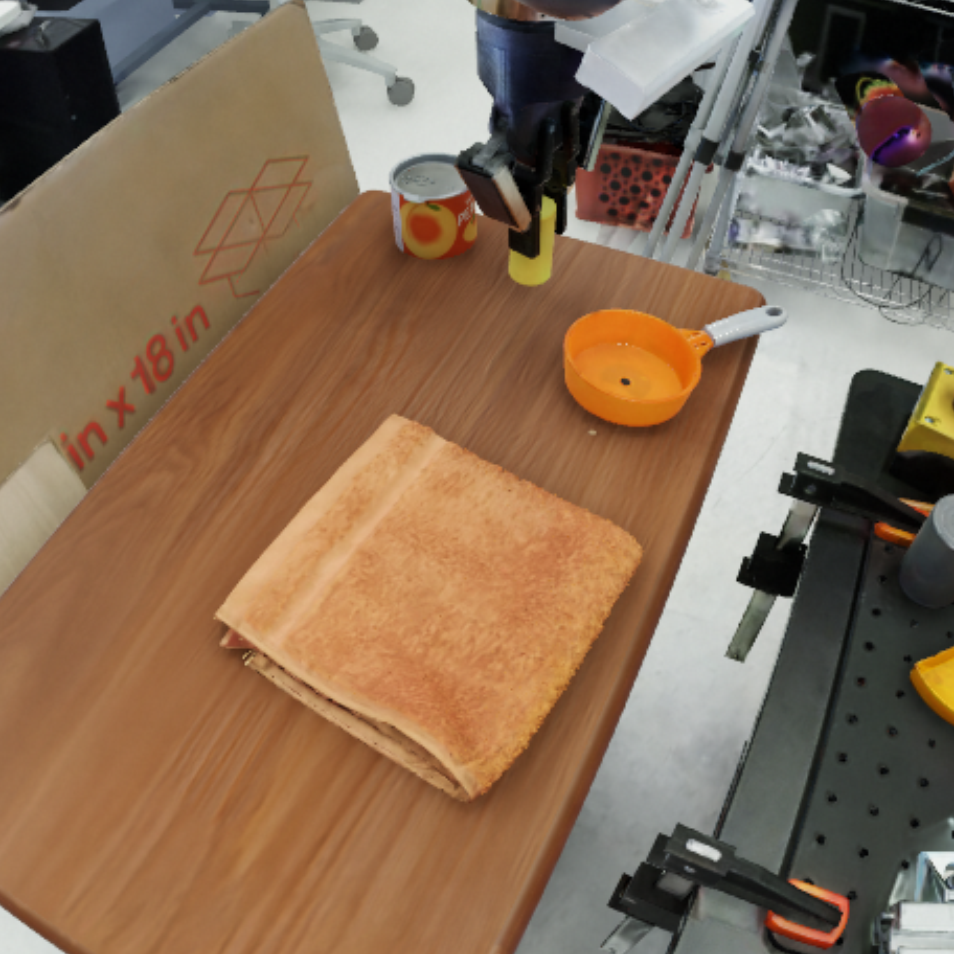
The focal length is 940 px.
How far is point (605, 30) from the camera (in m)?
0.468
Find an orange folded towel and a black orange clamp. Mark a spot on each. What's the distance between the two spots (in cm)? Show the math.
Orange folded towel: at (463, 609), depth ≈ 46.9 cm
Black orange clamp: at (672, 890), depth ≈ 44.2 cm
Offset across the image ≈ 19.0 cm
Depth offset = 46.9 − 44.2 = 2.7 cm
Straight-line distance = √(offset across the image² + depth offset²) = √(19.0² + 2.7²) = 19.2 cm
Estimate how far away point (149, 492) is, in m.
0.561
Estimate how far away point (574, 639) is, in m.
0.456
